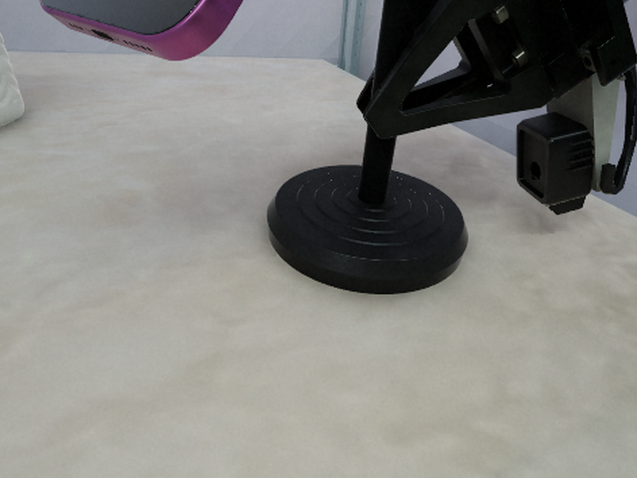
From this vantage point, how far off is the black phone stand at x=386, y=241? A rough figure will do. 20 centimetres
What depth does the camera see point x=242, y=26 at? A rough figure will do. 62 centimetres
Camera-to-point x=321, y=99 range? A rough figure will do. 46 centimetres
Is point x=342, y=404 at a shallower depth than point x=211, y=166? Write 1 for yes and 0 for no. 1
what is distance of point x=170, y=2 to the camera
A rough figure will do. 9 centimetres
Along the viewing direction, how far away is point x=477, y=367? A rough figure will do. 16 centimetres
